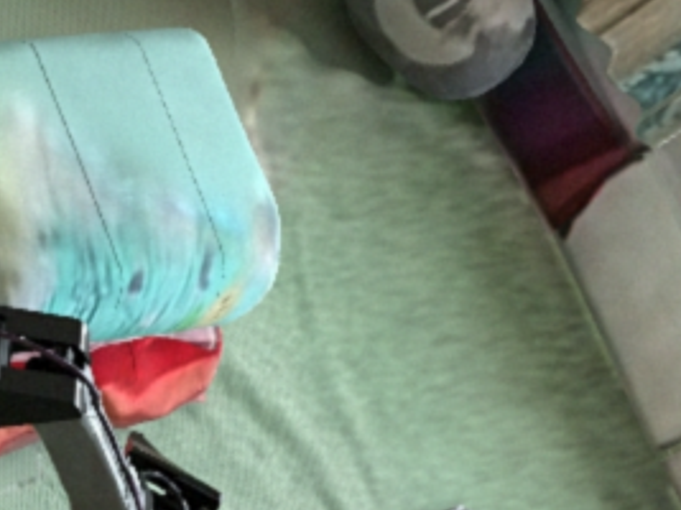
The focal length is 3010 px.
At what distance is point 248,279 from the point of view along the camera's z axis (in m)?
3.053

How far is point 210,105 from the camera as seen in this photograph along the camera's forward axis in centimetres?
308.6

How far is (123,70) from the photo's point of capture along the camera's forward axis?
298.6cm

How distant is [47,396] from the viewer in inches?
98.09

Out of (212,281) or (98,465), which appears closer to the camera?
(98,465)

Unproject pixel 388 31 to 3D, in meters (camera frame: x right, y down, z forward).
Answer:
(0.060, -0.276, 3.736)

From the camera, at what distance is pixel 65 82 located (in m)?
2.902

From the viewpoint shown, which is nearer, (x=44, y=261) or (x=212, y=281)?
(x=44, y=261)

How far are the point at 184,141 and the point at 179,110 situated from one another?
0.116 ft

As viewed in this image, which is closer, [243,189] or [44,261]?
[44,261]

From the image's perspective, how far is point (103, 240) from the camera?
285.3 cm

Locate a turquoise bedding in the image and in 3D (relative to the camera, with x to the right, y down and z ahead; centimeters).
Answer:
[144, 195], at (-19.1, -5.8, 293.1)

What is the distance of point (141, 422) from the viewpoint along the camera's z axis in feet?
10.221

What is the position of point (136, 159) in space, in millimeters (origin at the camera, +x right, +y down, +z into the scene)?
(-199, -94, 2943)

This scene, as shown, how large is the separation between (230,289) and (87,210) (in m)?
0.231

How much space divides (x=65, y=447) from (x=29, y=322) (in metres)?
0.117

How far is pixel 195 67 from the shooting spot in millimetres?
3092

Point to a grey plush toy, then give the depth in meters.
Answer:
(442, 21), 3.694 meters

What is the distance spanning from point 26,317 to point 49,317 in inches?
0.78
